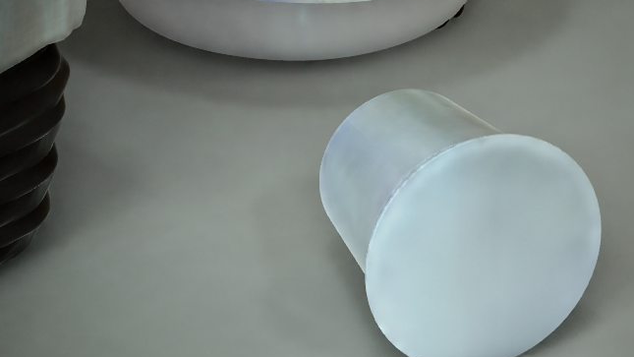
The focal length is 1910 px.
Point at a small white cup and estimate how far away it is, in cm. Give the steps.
Location: (418, 172)
Edge pixels: (319, 179), (581, 295)
Span in pixels = √((581 - 319)² + (295 - 179)²) = 287 px
Real span ≈ 5.9 cm
Distance from the camera = focal length × real span / span in pixels = 1910 × 5.9 / 287 = 39.3 cm
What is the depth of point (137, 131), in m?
0.457
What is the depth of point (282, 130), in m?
0.458
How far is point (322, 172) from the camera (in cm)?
40.1
